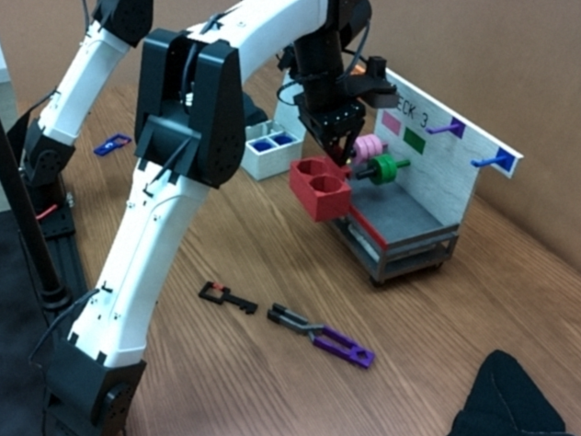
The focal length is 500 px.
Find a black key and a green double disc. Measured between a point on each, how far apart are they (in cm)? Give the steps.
Black key: at (202, 294), depth ≈ 77.2 cm
Green double disc: at (380, 162), depth ≈ 79.2 cm
Gap across the image ≈ 34.6 cm
Depth gap = 79.2 - 77.2 = 2.0 cm
Straight-line distance = √(gap across the image² + depth gap²) = √(34.6² + 2.0²) = 34.7 cm
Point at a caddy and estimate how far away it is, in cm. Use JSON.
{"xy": [326, 196], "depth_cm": 72.7}
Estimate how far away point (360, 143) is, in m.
0.838
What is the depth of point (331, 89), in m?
0.650
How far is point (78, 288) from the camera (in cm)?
77.5
